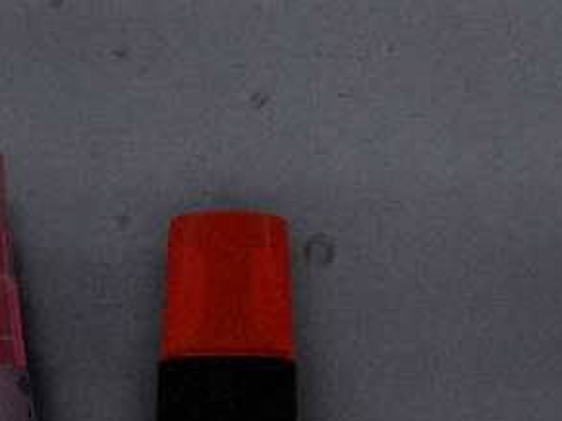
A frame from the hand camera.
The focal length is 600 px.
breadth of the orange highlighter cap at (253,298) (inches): 1.0
